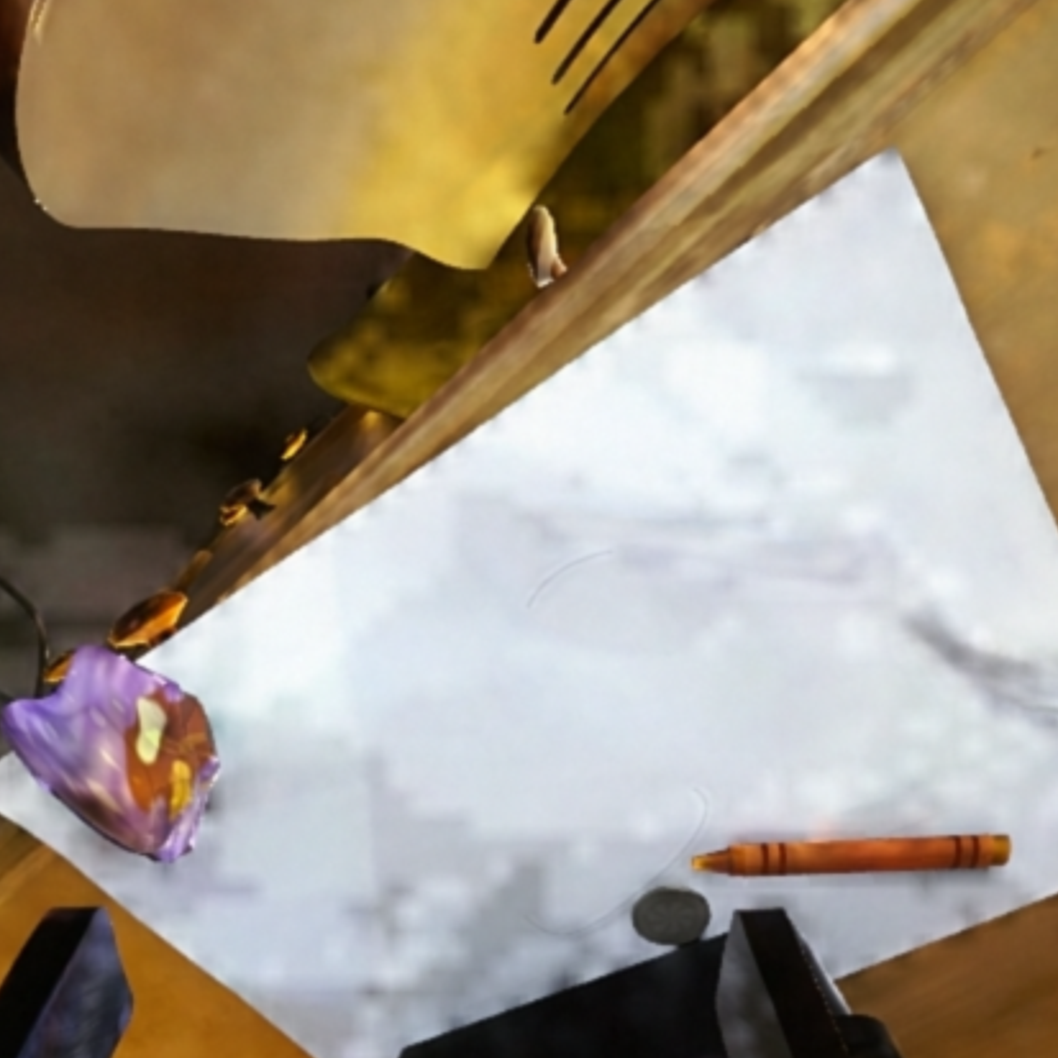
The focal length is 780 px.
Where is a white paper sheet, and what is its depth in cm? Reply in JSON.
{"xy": [495, 787], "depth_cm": 22.4}
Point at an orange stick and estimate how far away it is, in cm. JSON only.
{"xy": [905, 859], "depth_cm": 22.4}
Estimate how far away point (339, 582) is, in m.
0.196
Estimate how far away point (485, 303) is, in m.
0.456
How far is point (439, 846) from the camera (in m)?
0.233
